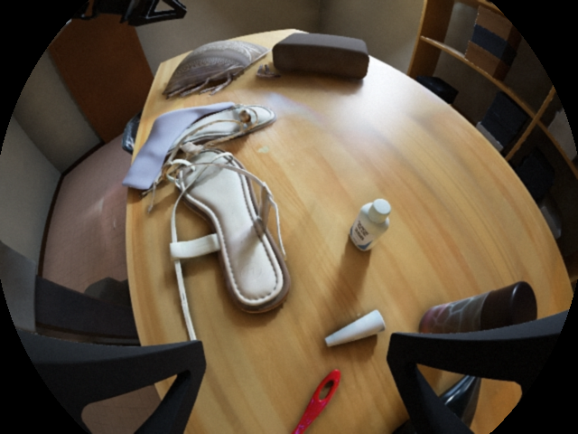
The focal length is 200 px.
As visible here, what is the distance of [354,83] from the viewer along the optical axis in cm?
41.0

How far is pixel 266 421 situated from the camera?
127mm

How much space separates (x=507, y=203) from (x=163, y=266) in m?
0.585

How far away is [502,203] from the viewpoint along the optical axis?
233mm

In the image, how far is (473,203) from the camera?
0.772 feet

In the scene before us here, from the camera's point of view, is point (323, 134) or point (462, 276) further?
point (323, 134)

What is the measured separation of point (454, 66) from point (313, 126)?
58.38 inches

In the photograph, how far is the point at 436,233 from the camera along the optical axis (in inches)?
8.51

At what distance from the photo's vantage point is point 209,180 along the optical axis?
0.254 metres

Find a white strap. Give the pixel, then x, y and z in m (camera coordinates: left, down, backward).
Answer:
[178, 274], at (0.120, 0.062, -0.193)

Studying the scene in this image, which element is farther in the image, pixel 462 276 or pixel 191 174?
pixel 191 174

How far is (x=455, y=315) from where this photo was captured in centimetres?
11.5

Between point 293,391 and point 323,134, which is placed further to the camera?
point 323,134

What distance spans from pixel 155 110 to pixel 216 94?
0.177 m

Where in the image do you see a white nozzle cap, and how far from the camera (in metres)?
[376,324], 0.156 metres

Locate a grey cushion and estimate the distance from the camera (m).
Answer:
(241,57), 0.433 m

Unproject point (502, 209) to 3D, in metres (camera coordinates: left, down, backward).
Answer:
(-0.396, -0.014, -0.227)

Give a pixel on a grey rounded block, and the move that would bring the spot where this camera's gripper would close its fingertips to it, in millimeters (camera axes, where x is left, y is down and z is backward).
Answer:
(336,51), offset (-109, -448, -296)

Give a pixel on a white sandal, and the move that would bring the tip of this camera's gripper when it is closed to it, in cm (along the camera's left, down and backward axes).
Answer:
(224,185), offset (8.5, -9.5, -18.2)

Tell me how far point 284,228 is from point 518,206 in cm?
49.0

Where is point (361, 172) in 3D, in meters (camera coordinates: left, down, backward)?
(-0.101, -0.062, -0.266)

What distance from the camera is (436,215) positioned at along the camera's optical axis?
22.9cm
